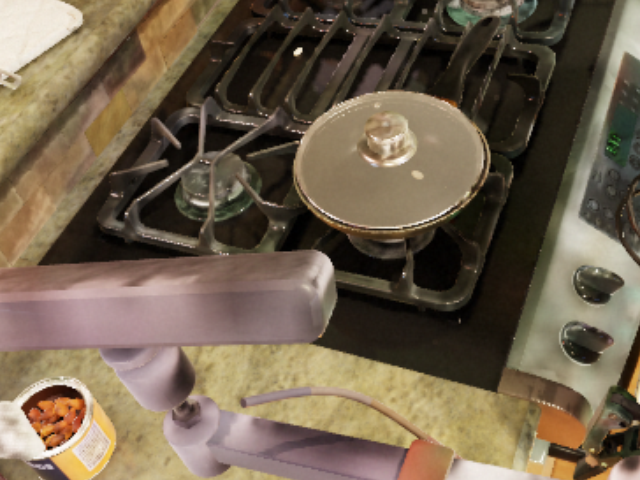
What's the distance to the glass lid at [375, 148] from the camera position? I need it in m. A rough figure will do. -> 0.74 m.
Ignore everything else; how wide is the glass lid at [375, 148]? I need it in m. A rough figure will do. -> 0.19 m.
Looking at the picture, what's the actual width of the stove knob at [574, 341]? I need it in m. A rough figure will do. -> 0.05 m.
